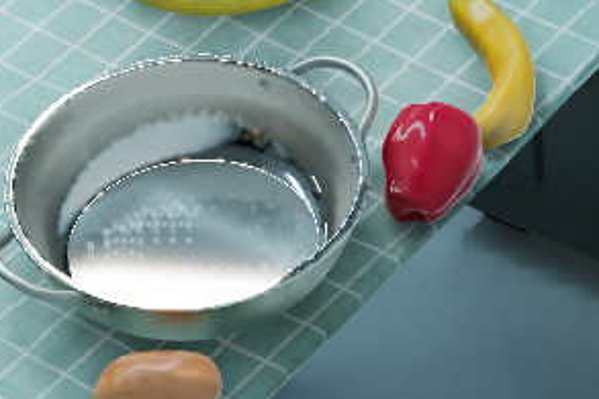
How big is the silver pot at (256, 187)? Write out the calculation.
Physical span ~ 27.4 cm
Edges: (4, 198), (367, 198)
Apparent span = 367 - 4 = 363 px
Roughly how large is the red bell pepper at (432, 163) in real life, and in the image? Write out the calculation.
Physical span ~ 9.2 cm
Edges: (432, 102), (432, 223)
Apparent span = 223 - 102 = 121 px
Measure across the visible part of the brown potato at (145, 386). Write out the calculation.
Physical span ~ 9.2 cm
Edges: (94, 391), (220, 379)
Apparent span = sqrt((220 - 94)**2 + (391 - 379)**2) = 127 px
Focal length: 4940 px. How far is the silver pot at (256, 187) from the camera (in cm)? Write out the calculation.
Depth = focal length * physical span / apparent span = 4940 * 27.4 / 363 = 372.9 cm
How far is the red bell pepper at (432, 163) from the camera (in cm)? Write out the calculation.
Depth = focal length * physical span / apparent span = 4940 * 9.2 / 121 = 375.6 cm
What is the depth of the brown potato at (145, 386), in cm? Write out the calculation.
Depth = focal length * physical span / apparent span = 4940 * 9.2 / 127 = 357.9 cm
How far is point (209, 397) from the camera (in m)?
3.59
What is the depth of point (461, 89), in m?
3.87
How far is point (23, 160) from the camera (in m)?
3.76
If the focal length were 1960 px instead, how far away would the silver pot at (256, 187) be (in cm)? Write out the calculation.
Depth = focal length * physical span / apparent span = 1960 * 27.4 / 363 = 147.9 cm
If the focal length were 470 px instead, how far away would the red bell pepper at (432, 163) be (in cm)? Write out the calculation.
Depth = focal length * physical span / apparent span = 470 * 9.2 / 121 = 35.7 cm
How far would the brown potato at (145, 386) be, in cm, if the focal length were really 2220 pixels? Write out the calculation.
Depth = focal length * physical span / apparent span = 2220 * 9.2 / 127 = 160.8 cm
